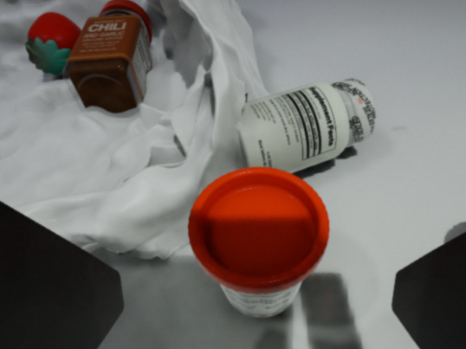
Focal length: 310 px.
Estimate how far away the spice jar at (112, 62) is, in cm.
22.6
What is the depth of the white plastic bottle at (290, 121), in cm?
17.4
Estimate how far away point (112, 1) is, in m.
0.258
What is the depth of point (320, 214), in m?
0.113
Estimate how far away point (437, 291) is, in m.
0.066
